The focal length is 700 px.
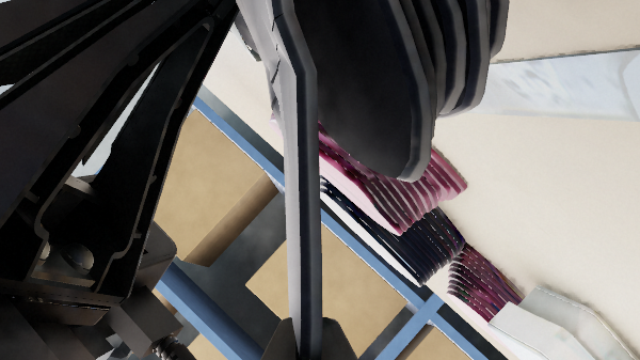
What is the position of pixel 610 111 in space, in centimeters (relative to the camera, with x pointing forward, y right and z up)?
(19.6, 8.2, 1.9)

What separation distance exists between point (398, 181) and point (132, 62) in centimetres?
26.0

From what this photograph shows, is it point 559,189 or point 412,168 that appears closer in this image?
point 412,168

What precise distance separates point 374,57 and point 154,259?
0.463 ft

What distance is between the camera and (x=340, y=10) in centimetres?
11.0

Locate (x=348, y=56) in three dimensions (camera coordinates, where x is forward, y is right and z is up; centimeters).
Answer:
(11.4, 0.5, 2.0)

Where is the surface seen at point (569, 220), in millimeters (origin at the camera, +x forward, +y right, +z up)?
(304, 109, -18)

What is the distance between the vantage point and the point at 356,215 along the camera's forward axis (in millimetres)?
473

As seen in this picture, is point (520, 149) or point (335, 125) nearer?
point (335, 125)

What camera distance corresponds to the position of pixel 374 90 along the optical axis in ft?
0.350

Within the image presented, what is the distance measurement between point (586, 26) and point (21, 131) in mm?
133

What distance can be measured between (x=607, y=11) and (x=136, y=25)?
0.349 feet

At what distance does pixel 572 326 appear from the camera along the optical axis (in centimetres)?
40.0

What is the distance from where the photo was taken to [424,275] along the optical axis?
0.489 metres

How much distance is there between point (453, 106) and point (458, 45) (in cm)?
1.4

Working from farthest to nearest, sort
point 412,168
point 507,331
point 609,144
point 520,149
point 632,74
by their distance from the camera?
point 507,331, point 520,149, point 609,144, point 632,74, point 412,168

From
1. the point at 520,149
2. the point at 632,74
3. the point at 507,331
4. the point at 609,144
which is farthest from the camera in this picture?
the point at 507,331

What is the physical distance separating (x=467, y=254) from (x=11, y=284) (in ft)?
1.402

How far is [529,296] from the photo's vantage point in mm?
451

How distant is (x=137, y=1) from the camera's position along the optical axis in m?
0.138

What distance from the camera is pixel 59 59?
0.131 metres

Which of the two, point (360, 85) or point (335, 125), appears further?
point (335, 125)

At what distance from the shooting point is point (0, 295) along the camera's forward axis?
0.128m
